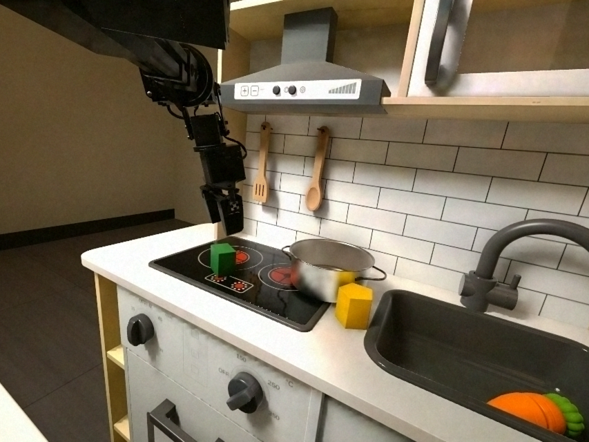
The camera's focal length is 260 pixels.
Find out if the spot at pixel (188, 293) is farther than 17 centimetres from the camera
(1) Yes
(2) No
1
Which is nearer to the camera, would you say: the spot at pixel (266, 310) or the silver pot @ (343, 264)?
(1) the spot at pixel (266, 310)
(2) the silver pot @ (343, 264)
1
Say whether the tap lever @ (514, 284) sits closer to the lens than the yellow block @ (355, 307) does.
(1) No
(2) Yes
1
What distance separates the silver pot @ (343, 264) from the wooden spoon @ (316, 190)?
(1) 134.8 centimetres
(2) 63.7 centimetres
(3) 30.1 centimetres
(4) 14.2 centimetres
4
camera to the wooden spoon @ (316, 190) distance pls
(1) 18.5 centimetres
(2) 11.6 centimetres
(3) 29.4 centimetres
(4) 46.7 centimetres
4
How far into the scene is the green block @ (228, 263), counting from the camera?
(1) 75.3 centimetres
(2) 36.9 centimetres
(3) 153.5 centimetres
(4) 313.0 centimetres
2
Is the camera more than 90 centimetres away from the spot at pixel (358, 250)?
(1) No
(2) Yes
1
How far away does the spot at pixel (81, 406) sit from the point where this was shot?
(1) 46.5 centimetres
(2) 19.0 centimetres
(3) 29.7 centimetres
(4) 72.8 centimetres
4
